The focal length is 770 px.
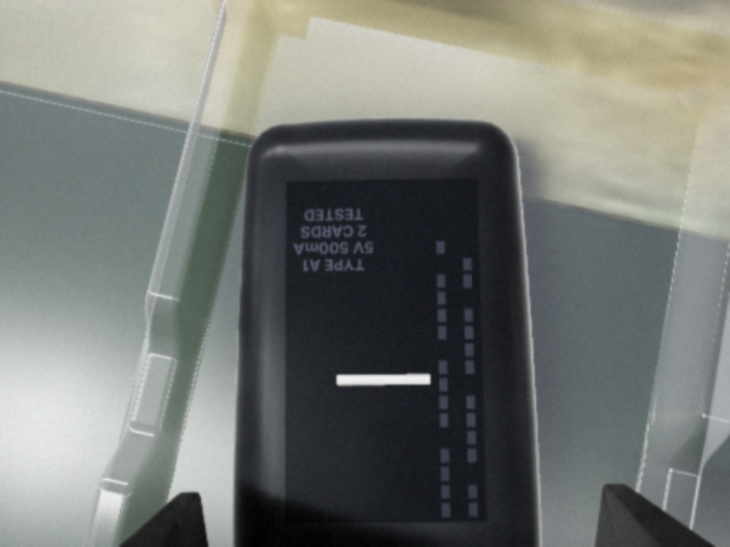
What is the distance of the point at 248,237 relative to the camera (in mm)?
122

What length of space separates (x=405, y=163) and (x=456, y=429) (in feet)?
0.137

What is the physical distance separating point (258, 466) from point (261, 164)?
0.047 m

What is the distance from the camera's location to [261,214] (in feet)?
0.397

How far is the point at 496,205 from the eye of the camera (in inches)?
4.71

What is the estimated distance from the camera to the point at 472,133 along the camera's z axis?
12.2cm

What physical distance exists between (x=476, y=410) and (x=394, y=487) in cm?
1.7

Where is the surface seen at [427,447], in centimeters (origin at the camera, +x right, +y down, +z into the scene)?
(0.9, 2.6, 11.5)

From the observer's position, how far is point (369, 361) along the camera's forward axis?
0.116m

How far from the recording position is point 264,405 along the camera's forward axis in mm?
117

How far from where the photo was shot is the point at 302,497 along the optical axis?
11.5 centimetres

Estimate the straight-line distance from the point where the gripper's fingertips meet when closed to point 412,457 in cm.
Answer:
0.9

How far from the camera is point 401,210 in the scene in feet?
0.390

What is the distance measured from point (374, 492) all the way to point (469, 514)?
15 millimetres

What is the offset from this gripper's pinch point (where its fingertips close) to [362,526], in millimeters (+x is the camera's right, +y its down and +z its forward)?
(-6, 1, 0)

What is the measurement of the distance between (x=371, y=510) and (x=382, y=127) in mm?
59

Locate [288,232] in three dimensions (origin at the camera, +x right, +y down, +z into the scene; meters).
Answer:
(-0.012, -0.006, 0.119)

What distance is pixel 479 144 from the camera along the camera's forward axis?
0.396 ft

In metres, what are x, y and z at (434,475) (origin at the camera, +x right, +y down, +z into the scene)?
(0.010, 0.030, 0.114)

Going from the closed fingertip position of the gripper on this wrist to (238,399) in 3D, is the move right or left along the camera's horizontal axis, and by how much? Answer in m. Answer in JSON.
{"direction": "left", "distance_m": 0.025}

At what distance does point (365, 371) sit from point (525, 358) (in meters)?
0.025
